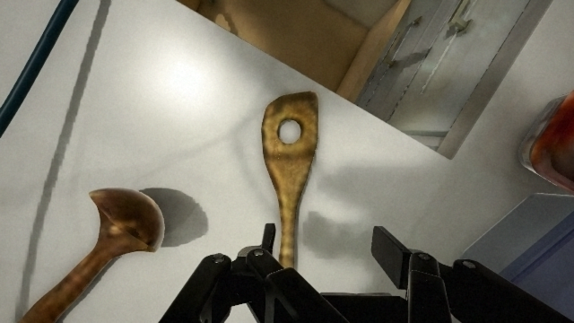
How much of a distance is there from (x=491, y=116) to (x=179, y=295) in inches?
12.93

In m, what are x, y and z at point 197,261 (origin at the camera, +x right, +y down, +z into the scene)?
(-0.102, 0.114, 0.253)

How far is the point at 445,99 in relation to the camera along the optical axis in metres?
0.34

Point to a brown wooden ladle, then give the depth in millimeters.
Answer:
(120, 234), 238 millimeters

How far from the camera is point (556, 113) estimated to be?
8.76 inches

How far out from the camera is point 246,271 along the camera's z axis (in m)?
0.10

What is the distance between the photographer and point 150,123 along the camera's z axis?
227mm

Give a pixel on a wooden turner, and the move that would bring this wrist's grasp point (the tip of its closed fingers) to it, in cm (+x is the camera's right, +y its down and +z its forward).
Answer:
(291,173), offset (-2.1, -4.0, 7.0)

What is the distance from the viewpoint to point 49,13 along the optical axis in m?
0.21

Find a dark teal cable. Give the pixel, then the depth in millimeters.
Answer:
[13,100], 180 millimeters

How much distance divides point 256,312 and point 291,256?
0.15 metres

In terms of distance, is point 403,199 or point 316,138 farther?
point 403,199

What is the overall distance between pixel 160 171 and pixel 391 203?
0.26 m

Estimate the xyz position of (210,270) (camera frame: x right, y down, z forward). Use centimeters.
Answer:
(-3.3, 4.7, 9.5)

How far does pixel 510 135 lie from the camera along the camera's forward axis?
250 millimetres

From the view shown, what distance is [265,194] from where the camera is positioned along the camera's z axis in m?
0.24

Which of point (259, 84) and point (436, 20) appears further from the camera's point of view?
point (436, 20)

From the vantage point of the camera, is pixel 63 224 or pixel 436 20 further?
pixel 436 20

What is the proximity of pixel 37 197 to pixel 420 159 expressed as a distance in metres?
0.41

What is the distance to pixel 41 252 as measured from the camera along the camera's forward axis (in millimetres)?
242
